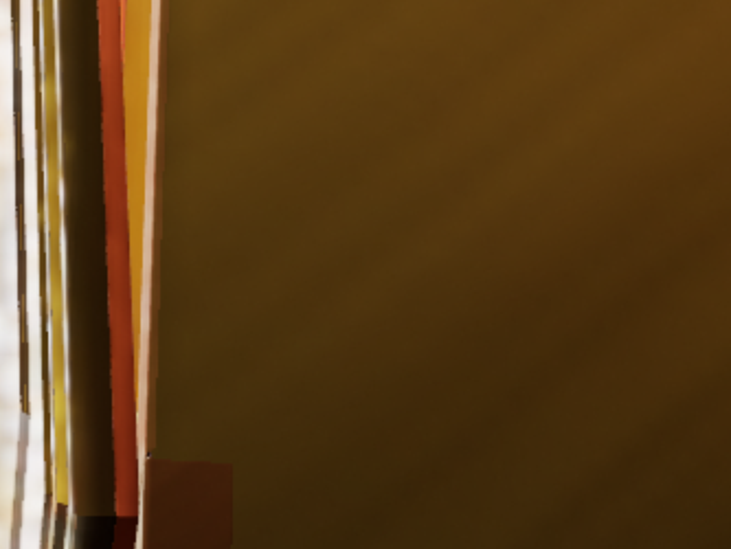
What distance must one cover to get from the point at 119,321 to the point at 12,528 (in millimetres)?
113

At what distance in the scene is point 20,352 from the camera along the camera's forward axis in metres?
0.97

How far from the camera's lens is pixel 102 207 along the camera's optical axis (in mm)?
931

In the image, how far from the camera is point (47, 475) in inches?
35.82

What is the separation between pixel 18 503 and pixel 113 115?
10.8 cm

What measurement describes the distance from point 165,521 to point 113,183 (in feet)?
0.30

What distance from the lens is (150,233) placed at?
92.1 centimetres

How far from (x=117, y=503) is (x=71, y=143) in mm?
88

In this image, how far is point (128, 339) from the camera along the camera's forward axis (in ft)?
3.00

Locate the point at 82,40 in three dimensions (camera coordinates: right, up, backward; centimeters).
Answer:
(-6.2, 5.1, -95.3)

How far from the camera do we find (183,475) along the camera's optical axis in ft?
2.90

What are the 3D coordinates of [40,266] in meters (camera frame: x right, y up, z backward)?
(-0.070, 0.002, -0.936)

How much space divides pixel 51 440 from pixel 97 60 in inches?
3.54

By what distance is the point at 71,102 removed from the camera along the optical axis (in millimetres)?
944

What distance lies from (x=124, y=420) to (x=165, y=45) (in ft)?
0.28

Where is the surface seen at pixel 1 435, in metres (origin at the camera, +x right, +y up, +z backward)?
(-0.099, -0.044, -1.188)

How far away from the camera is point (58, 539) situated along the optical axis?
3.001 feet

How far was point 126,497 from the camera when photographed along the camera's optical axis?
896 millimetres
